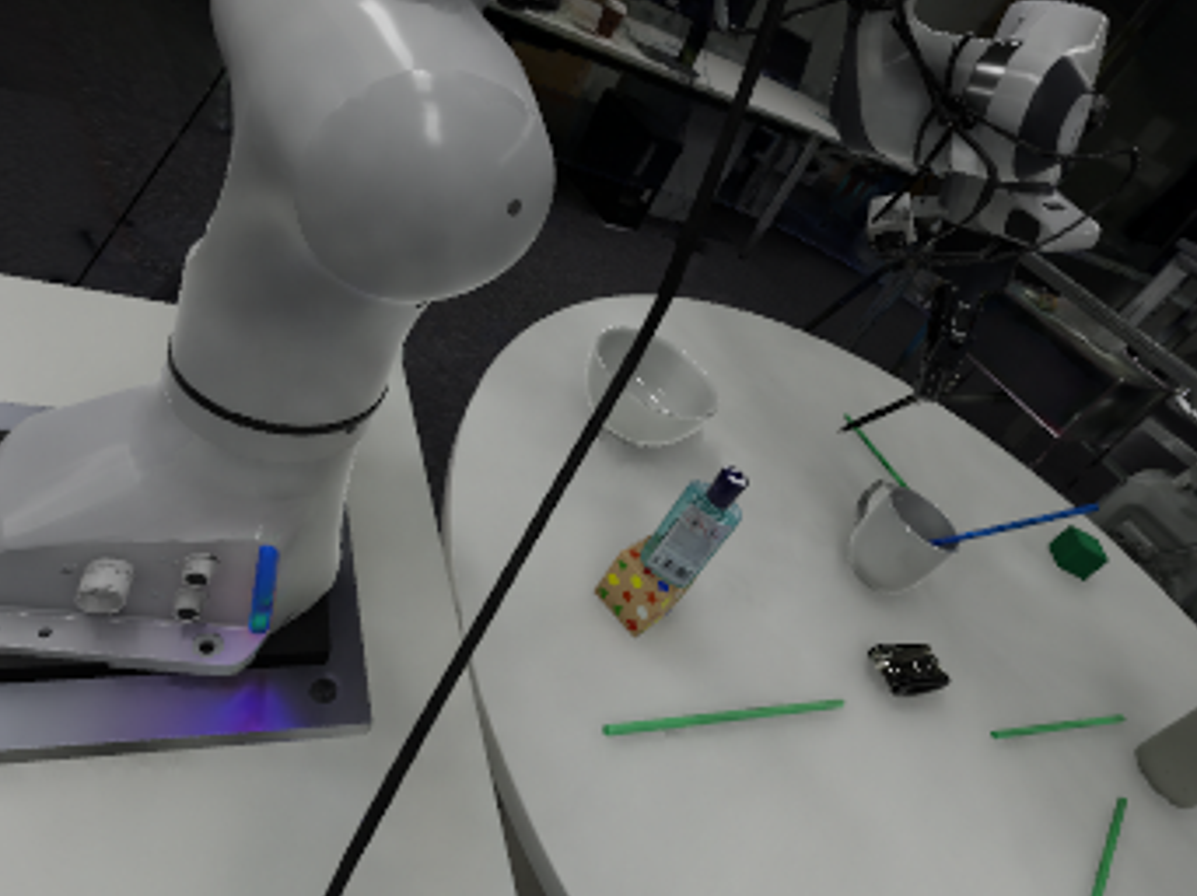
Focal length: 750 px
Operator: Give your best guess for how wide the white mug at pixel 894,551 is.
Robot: 12.2 centimetres
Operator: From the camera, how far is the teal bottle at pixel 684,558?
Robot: 59.9 centimetres
